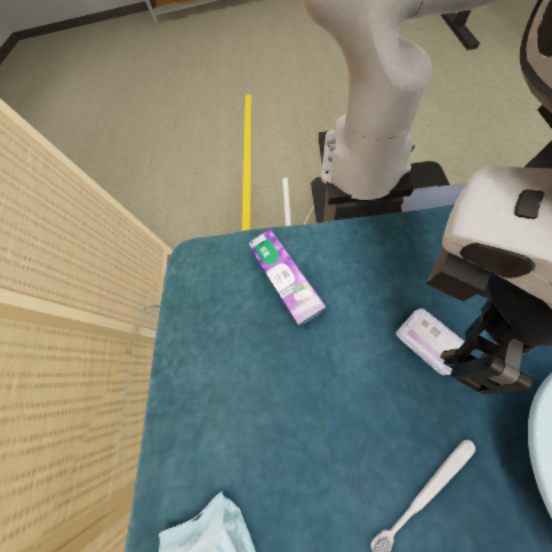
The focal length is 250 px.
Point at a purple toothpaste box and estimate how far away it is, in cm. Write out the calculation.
Pixel: (282, 271)
Edge pixels: (259, 236), (314, 318)
Apparent size = √((314 - 259)² + (318 - 236)²) = 99 px
Real size ≈ 18.3 cm
Depth = focal length × real size / apparent size = 250 × 18.3 / 99 = 46.2 cm
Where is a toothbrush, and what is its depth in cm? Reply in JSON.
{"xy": [459, 455], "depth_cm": 33.6}
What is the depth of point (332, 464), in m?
0.358
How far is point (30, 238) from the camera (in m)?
0.676
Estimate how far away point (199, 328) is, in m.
0.473
